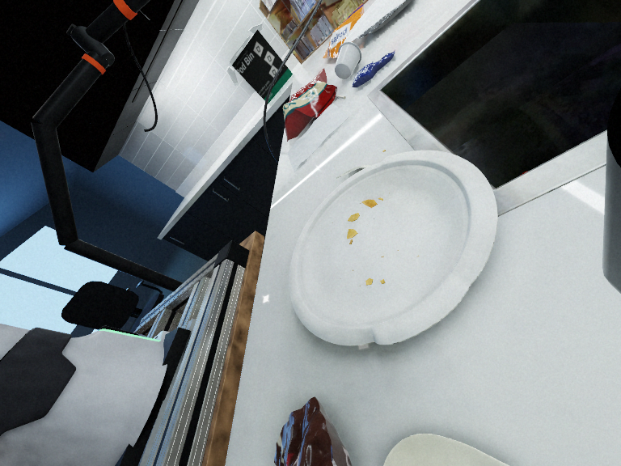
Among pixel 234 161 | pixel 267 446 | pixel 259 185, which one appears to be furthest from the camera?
pixel 259 185

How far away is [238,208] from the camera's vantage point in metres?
1.694

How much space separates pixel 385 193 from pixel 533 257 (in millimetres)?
102

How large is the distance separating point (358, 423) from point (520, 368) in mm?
74

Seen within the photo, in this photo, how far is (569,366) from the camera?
0.074 meters

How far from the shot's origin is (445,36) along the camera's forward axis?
27.1cm

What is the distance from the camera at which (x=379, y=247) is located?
0.510 feet

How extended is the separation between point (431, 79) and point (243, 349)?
0.456 metres

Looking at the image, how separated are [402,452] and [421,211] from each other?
123mm

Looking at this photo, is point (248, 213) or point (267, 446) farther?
point (248, 213)

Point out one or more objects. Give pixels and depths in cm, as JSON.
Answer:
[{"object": "blue candy wrapper", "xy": [368, 71], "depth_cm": 34.3}, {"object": "small white cup", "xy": [347, 67], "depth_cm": 42.4}, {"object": "red bag", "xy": [314, 91], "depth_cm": 45.1}, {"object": "white napkin", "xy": [311, 140], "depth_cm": 38.4}, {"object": "white plate", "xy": [400, 267], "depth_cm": 13.6}]

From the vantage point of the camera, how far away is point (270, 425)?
0.141 metres

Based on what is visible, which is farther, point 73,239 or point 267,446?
point 73,239

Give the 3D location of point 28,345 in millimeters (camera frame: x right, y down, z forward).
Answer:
(-282, 113, 221)

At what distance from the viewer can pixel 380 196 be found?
183 millimetres

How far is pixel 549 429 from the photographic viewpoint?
0.230 ft

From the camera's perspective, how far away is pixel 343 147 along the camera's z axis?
289 millimetres

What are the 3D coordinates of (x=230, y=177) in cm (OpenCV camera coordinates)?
(-54.6, -38.0, 151.3)
